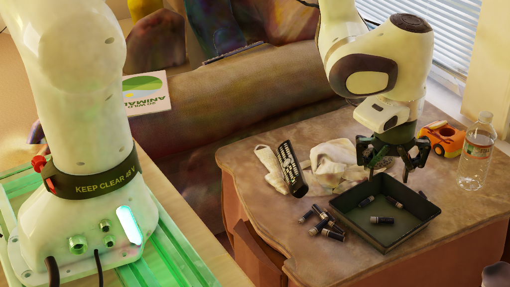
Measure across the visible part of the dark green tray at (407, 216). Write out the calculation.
Physical size ≈ 16.8 cm
Opposite edges: (353, 186), (415, 234)
Size in pixels = √((415 - 353)² + (234 - 186)²) = 78 px
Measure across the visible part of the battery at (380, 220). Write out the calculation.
Physical size ≈ 5.0 cm
Opposite edges: (370, 220), (393, 220)
Size in pixels = 393 - 370 = 23 px
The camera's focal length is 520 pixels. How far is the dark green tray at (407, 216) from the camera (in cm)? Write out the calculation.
Depth = focal length · physical size / size in pixels = 520 · 16.8 / 78 = 112.0 cm
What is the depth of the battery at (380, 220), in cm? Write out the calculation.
Depth = focal length · physical size / size in pixels = 520 · 5.0 / 23 = 113.0 cm
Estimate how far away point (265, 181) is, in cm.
128.1
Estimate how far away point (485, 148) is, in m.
1.14
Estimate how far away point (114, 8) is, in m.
2.56
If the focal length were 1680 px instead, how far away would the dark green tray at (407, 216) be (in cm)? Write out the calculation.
Depth = focal length · physical size / size in pixels = 1680 · 16.8 / 78 = 361.8 cm
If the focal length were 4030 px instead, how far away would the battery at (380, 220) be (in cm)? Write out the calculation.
Depth = focal length · physical size / size in pixels = 4030 · 5.0 / 23 = 876.1 cm
